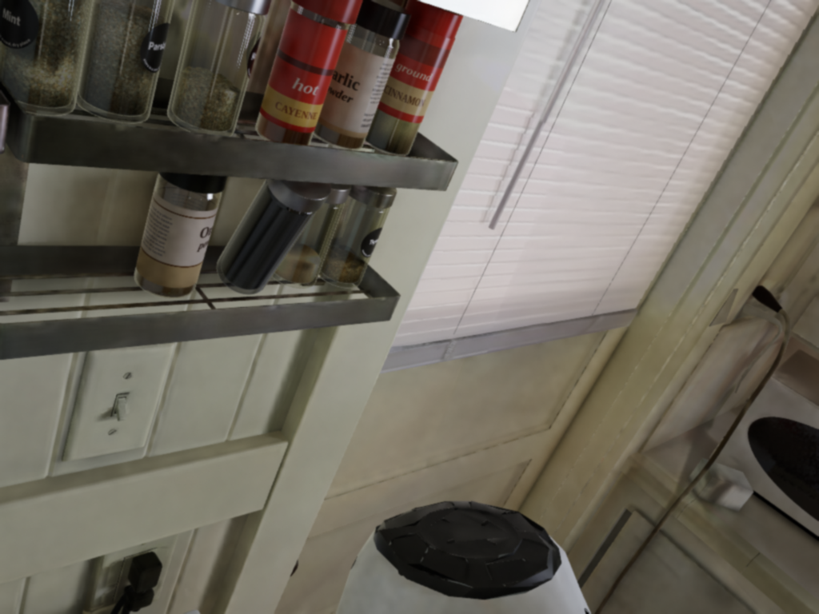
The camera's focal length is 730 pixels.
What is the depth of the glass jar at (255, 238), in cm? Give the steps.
Actual size ≈ 4.0 cm
Edge pixels: (237, 226), (284, 257)
Size in pixels = √((284 − 237)² + (257 − 226)²) = 56 px
Depth = focal length × actual size / size in pixels = 730 × 4.0 / 56 = 52.1 cm
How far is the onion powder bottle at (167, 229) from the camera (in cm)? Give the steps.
Actual size ≈ 4.2 cm
Edge pixels: (145, 223), (208, 241)
Size in pixels = √((208 − 145)² + (241 − 223)²) = 66 px
Depth = focal length × actual size / size in pixels = 730 × 4.2 / 66 = 46.5 cm
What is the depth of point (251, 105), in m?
0.513
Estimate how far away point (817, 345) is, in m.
1.579
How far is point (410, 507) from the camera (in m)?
1.374
